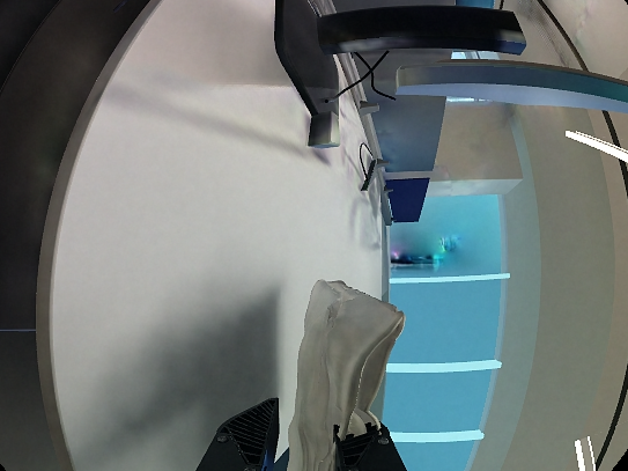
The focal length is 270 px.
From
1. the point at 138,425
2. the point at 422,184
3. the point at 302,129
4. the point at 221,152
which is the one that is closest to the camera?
the point at 138,425

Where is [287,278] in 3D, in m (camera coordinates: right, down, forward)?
(-0.028, 0.045, 0.280)

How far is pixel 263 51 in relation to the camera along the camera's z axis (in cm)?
22.9

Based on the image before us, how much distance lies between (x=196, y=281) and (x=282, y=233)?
13.1 centimetres

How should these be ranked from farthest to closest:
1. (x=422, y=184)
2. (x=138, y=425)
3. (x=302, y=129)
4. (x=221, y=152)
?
(x=422, y=184), (x=302, y=129), (x=221, y=152), (x=138, y=425)

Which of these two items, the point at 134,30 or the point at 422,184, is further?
the point at 422,184

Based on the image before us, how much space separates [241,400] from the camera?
0.183 m

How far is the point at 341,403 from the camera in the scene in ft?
0.335

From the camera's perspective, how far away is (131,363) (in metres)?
0.099

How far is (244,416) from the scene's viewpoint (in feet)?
0.370

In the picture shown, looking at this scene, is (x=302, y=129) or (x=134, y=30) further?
(x=302, y=129)

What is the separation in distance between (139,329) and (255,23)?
28.4 cm

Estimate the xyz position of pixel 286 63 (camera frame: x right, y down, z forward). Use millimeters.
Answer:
(-32, -204, 271)

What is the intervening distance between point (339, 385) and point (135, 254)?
11.3 centimetres

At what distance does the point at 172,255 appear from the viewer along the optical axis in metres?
0.134

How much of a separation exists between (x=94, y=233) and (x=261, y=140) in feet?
0.575

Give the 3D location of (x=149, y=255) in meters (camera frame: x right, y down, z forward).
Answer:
(-0.083, 0.011, 0.118)

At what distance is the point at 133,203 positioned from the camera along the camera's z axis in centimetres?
10.9

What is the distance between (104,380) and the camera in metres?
0.082

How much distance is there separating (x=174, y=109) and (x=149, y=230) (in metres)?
0.073

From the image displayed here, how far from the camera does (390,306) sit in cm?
12.0

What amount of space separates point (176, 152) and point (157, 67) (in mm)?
53

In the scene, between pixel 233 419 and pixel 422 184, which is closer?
pixel 233 419
